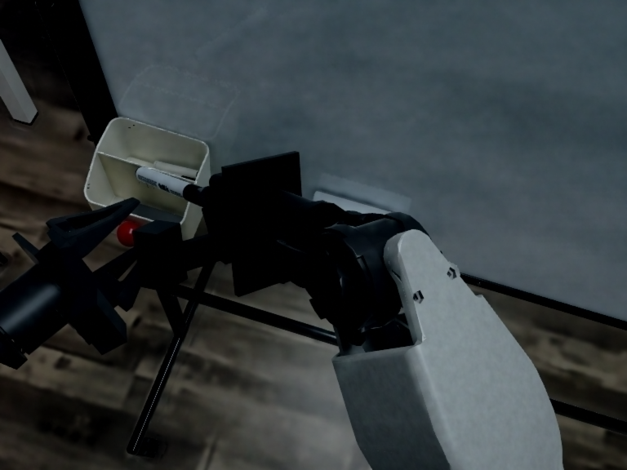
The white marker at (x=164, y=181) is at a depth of 612 mm.
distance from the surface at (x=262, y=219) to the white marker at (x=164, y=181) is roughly 196 mm
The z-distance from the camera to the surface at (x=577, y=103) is 515 mm.
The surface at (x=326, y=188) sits 746 mm from the camera.
